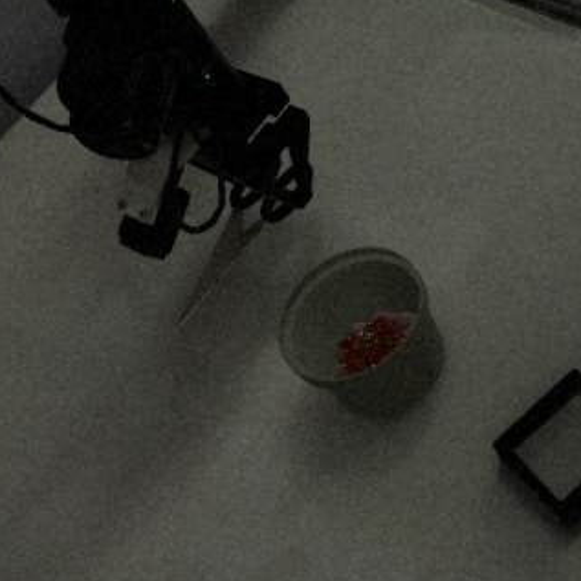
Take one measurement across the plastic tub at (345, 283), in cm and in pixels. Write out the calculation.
Real size ≈ 11.2 cm
Edge pixels: (295, 285), (441, 367)
Size in pixels = √((441 - 295)² + (367 - 285)²) = 167 px
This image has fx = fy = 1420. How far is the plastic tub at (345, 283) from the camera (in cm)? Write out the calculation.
Depth = focal length · real size / size in pixels = 1420 · 11.2 / 167 = 95.2 cm
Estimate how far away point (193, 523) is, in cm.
96.8
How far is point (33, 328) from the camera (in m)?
1.146
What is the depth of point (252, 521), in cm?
94.7
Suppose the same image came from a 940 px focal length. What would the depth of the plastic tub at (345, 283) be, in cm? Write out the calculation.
Depth = focal length · real size / size in pixels = 940 · 11.2 / 167 = 63.0 cm
